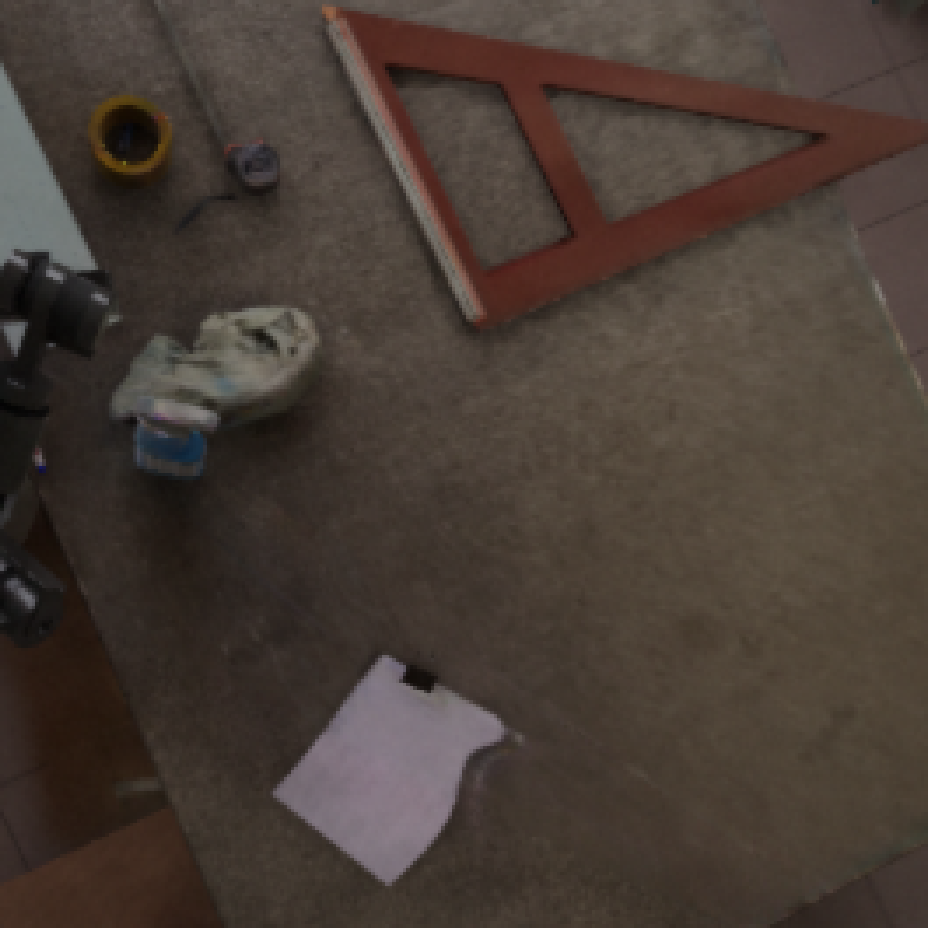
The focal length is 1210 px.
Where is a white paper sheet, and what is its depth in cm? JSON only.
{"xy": [386, 817], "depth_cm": 159.3}
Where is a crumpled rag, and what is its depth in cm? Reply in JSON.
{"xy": [239, 372], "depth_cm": 155.4}
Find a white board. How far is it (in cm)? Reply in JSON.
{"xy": [8, 166], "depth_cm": 155.7}
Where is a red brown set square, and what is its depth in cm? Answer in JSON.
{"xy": [495, 285], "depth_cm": 166.7}
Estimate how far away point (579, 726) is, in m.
1.659
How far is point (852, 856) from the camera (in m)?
1.725
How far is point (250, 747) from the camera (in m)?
1.567
